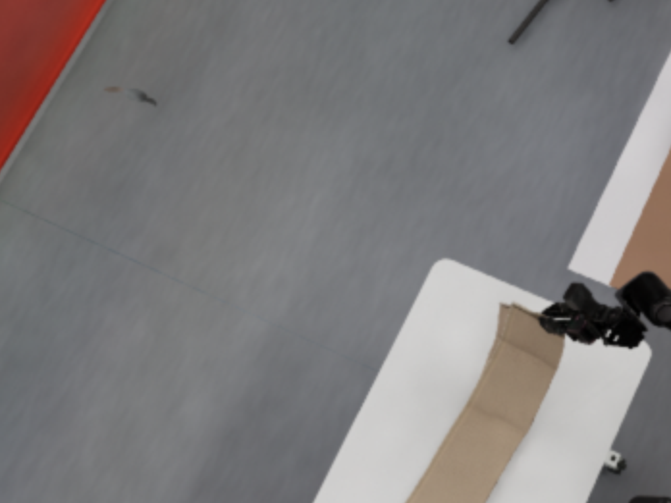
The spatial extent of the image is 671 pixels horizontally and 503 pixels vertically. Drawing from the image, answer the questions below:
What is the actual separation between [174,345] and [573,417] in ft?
4.822

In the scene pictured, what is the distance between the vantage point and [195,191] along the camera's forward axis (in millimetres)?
5224

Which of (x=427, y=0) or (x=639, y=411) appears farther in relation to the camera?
(x=427, y=0)

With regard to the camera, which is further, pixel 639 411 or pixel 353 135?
pixel 353 135

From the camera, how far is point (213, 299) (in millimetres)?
5072

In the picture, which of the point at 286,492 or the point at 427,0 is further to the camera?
the point at 427,0

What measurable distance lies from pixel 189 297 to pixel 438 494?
1395 mm

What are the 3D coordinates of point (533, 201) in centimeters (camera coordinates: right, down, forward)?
(61.0, -15.6, 511.9)

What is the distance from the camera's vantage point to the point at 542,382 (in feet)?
12.866

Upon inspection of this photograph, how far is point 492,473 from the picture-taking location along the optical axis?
3.953 meters

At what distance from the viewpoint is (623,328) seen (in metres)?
3.499

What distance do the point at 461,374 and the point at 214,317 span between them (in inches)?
46.74

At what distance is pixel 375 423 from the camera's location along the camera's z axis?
4.042 meters

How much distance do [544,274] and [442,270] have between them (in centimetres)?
90.1

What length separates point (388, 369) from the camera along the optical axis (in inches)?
161.28

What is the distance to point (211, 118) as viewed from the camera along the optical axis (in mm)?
5325

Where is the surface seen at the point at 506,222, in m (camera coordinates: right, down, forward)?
(0.524, -0.090, 5.097)
